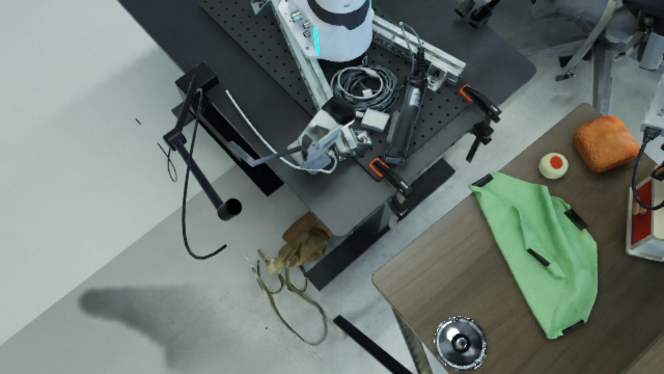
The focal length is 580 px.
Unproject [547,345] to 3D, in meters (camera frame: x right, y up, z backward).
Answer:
(0.398, -0.293, -1.068)

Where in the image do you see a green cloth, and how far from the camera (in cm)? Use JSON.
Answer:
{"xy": [527, 230], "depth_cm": 114.2}

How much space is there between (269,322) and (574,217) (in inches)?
38.62

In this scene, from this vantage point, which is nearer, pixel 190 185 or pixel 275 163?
pixel 275 163

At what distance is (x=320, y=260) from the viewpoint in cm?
185.1

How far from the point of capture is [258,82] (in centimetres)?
127.4

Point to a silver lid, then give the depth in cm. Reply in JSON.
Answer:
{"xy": [465, 348], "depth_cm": 106.1}

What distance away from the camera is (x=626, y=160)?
3.879 ft

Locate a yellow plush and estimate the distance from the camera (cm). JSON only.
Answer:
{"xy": [549, 162], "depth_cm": 117.5}

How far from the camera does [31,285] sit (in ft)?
5.912

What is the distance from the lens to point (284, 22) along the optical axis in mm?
1269

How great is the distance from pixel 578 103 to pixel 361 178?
1265mm

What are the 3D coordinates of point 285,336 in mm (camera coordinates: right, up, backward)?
(-141, -453, -1758)

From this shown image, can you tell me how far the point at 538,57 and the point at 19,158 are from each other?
1895mm

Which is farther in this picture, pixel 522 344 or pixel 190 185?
pixel 190 185

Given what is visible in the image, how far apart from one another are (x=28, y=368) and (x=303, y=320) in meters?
0.822

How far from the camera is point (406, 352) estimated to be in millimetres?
1746

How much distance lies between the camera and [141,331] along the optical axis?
1.754m

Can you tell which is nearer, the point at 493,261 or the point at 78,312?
the point at 493,261

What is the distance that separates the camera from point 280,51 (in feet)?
4.234
